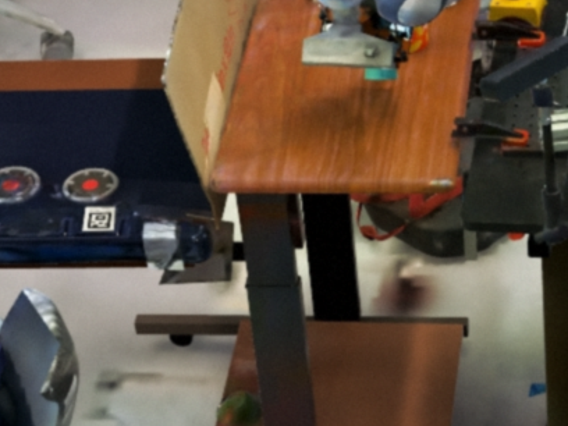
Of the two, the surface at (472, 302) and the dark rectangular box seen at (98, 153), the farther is the surface at (472, 302).
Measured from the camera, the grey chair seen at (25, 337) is 3.36 meters away.
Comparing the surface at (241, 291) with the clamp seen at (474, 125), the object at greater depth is the surface at (241, 291).
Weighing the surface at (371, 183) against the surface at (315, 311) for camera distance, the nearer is the surface at (371, 183).
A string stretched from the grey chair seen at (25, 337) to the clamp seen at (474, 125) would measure 0.70 meters.
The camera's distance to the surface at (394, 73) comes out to 3.65 meters.
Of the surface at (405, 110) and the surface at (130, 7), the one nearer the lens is the surface at (405, 110).
